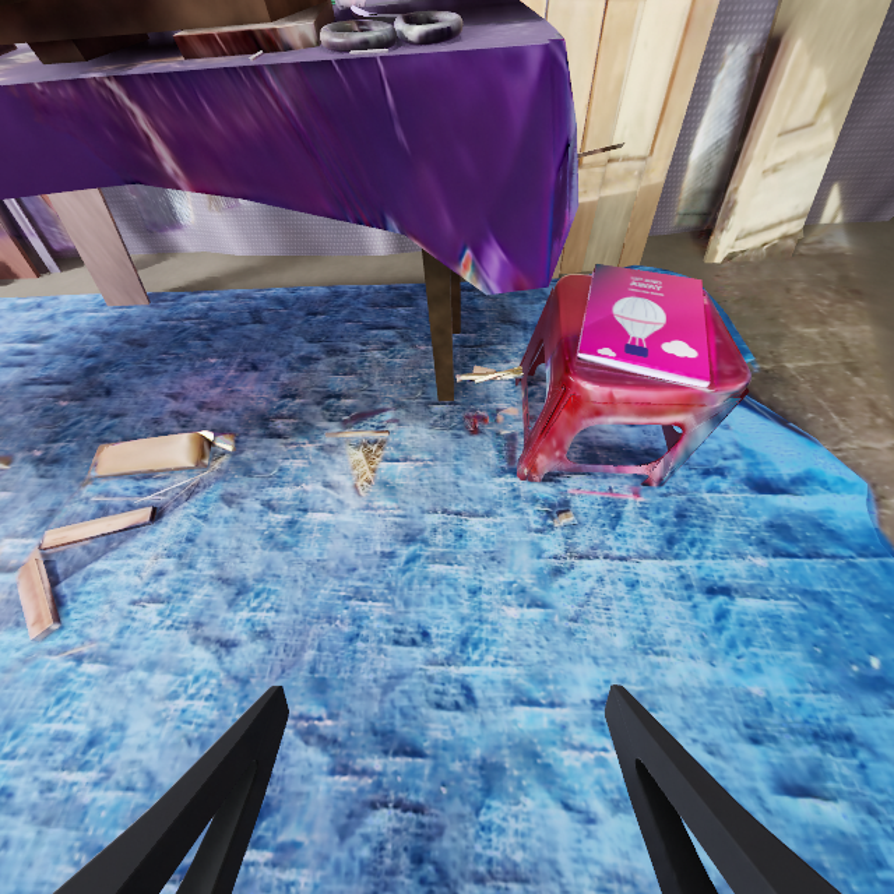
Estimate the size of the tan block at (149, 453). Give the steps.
Actual span ≈ 25.3 cm
Opposite edges: (92, 459), (210, 448)
Span in pixels = √((210 − 92)² + (459 − 448)²) = 119 px
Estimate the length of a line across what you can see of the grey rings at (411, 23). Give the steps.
Actual span ≈ 11.1 cm
Opposite edges: (320, 32), (462, 18)
Span in pixels = √((462 − 320)² + (32 − 18)²) = 143 px
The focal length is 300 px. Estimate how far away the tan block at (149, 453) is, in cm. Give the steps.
Distance from the camera = focal length × actual span / span in pixels = 300 × 25.3 / 119 = 63.8 cm
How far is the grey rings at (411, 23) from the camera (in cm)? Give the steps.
Distance from the camera = focal length × actual span / span in pixels = 300 × 11.1 / 143 = 23.3 cm
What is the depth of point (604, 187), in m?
0.838
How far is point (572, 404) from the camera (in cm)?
43.8
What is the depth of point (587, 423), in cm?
46.3
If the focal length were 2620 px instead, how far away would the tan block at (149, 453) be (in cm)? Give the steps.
Distance from the camera = focal length × actual span / span in pixels = 2620 × 25.3 / 119 = 557.0 cm
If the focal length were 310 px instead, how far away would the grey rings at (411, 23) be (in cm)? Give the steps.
Distance from the camera = focal length × actual span / span in pixels = 310 × 11.1 / 143 = 24.1 cm
